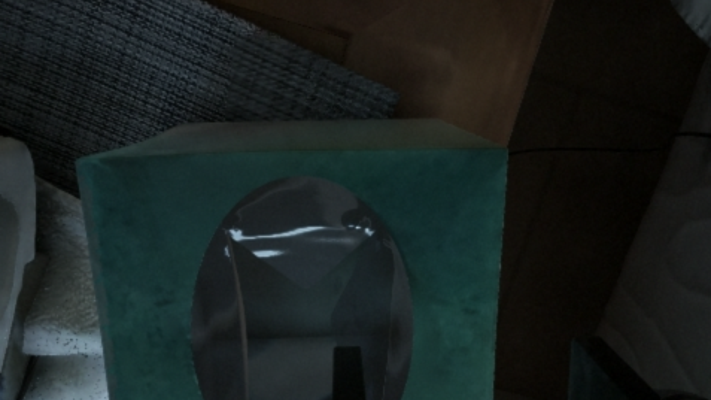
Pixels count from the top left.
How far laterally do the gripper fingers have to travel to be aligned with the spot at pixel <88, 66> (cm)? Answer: 14.0 left
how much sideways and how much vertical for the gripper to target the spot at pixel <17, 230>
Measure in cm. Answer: 15.8 left, 1.5 up
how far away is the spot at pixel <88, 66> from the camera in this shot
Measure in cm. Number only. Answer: 28.8
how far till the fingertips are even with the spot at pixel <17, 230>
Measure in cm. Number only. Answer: 10.4
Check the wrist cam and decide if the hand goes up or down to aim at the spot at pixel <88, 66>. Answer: up
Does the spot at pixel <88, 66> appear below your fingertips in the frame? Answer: no
